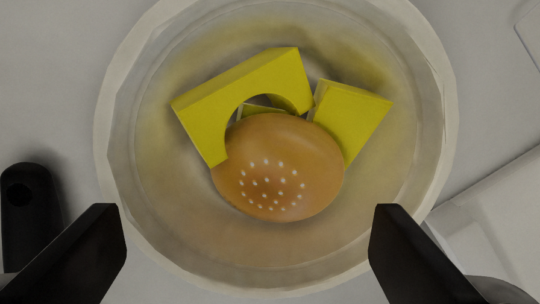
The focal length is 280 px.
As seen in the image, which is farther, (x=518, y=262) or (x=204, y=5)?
(x=518, y=262)

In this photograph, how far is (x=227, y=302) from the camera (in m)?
0.229

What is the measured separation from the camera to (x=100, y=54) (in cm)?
15.0

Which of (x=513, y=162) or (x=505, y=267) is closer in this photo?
(x=513, y=162)

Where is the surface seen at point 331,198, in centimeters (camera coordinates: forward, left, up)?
(15.6, -3.3, -2.5)

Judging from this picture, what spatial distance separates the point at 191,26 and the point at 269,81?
0.038 m

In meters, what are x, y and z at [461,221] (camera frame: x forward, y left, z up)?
(0.196, -0.128, -0.047)

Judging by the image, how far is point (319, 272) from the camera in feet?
0.504

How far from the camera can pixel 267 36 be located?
147mm

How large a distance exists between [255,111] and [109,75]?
2.63 inches

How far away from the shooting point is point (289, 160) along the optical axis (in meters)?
0.137

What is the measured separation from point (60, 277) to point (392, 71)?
0.452 feet

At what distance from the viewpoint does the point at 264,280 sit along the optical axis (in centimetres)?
15.2

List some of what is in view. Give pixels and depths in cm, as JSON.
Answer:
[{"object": "toy bun", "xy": [295, 169], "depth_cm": 13.9}, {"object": "yellow arch block", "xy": [239, 81], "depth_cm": 12.0}]

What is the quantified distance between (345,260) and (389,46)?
0.107 meters

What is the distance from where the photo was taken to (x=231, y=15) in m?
0.111

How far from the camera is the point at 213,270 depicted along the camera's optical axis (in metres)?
0.145

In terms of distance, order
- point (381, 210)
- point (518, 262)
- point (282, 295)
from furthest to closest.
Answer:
1. point (518, 262)
2. point (282, 295)
3. point (381, 210)
